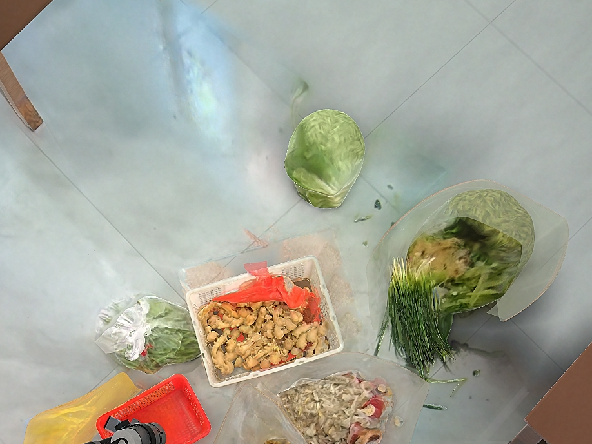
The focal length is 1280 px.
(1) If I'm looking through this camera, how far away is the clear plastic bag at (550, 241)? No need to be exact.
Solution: Around 15 ft.
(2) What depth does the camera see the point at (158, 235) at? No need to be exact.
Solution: About 15 ft from the camera.
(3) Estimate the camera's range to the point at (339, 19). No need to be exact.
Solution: I'd estimate 16 ft.
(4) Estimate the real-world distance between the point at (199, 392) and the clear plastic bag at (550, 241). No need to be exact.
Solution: My estimate is 4 ft.
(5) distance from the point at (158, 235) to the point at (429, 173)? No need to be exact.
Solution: 3 ft or so.
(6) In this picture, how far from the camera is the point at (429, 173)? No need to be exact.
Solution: Somewhere near 16 ft.
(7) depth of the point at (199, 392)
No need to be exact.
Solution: The point at (199, 392) sits about 15 ft away.
